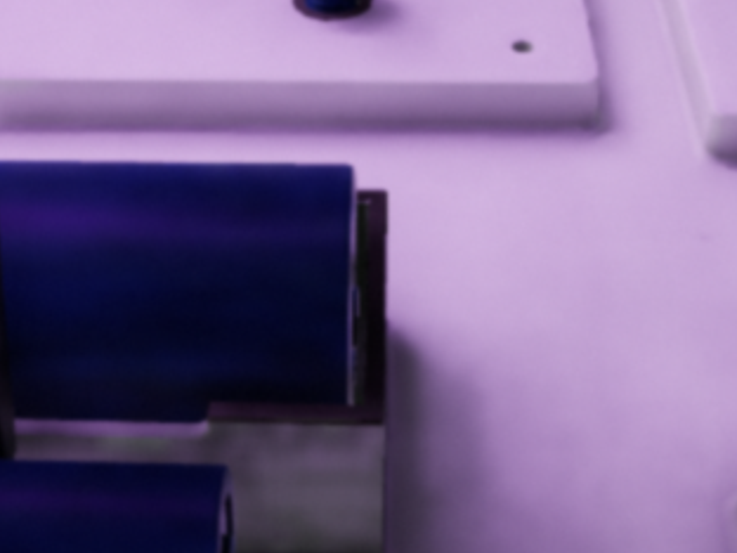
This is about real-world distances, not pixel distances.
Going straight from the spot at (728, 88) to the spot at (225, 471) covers 0.120 m.
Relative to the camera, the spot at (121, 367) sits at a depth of 0.150 m.
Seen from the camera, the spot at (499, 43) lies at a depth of 0.228 m.
